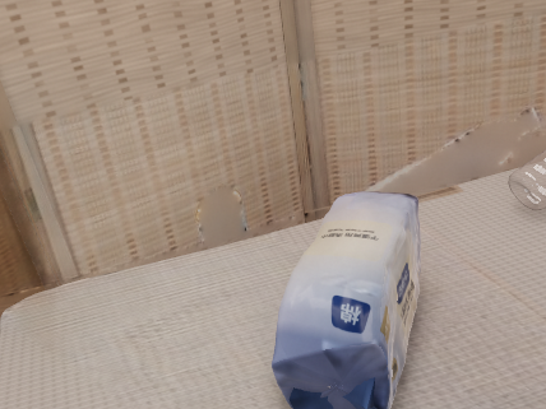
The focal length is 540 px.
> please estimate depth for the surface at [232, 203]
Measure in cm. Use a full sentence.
From where the picture was taken, the surface at [232, 203] is about 96.6 cm away.
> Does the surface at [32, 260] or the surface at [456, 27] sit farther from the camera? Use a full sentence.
Out of the surface at [32, 260] and the surface at [456, 27], the one further from the camera is the surface at [456, 27].
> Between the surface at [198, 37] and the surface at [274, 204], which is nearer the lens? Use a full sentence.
From the camera's viewpoint, the closer of the surface at [274, 204] and the surface at [198, 37] is the surface at [198, 37].
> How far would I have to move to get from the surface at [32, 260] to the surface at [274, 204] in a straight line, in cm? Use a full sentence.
The distance separating the surface at [32, 260] and the surface at [274, 204] is roughly 45.9 cm.
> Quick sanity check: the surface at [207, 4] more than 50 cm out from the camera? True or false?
True.
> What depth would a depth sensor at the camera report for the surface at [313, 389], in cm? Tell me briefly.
The surface at [313, 389] is at a depth of 42.8 cm.
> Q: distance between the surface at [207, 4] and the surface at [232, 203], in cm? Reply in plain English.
Straight-line distance, the surface at [207, 4] to the surface at [232, 203]: 33.6 cm.
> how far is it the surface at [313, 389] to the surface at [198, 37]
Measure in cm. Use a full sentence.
The 3D distance between the surface at [313, 389] and the surface at [198, 37] comes to 59.9 cm.
